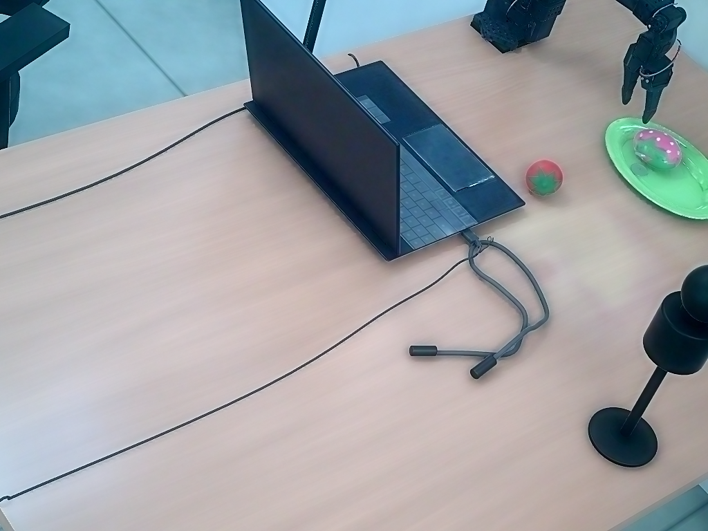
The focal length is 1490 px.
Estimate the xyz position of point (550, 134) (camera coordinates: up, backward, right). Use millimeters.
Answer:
(197, -2239, 295)

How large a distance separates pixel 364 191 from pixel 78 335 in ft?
1.372

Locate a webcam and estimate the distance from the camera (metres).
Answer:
[680,330], 1.661 metres

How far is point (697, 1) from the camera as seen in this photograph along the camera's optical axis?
244.9 cm

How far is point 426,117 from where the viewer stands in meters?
2.171

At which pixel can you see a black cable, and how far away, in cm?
(475, 370), 185.0 cm

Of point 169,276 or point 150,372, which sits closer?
point 150,372

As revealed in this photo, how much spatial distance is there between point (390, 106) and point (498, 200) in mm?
223

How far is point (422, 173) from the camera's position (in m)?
2.080

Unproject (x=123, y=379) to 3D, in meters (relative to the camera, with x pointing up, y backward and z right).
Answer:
(-0.133, -1.736, -0.269)

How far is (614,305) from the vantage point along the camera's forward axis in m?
2.011

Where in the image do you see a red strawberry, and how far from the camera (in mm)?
(547, 184), 2103 mm

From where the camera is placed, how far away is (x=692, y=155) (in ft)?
7.420

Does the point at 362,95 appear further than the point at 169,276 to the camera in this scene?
Yes

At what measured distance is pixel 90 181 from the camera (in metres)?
1.948

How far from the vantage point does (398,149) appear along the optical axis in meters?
1.765

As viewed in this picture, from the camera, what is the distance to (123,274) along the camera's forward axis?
184.9 cm

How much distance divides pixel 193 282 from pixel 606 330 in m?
0.552

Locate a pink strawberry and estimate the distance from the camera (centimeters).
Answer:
[667, 151], 220.6 centimeters

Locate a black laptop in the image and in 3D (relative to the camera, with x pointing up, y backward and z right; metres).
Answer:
[408,153], at (0.158, -2.103, 0.077)

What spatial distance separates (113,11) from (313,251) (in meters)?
1.617

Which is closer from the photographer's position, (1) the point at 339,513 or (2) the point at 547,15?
(1) the point at 339,513
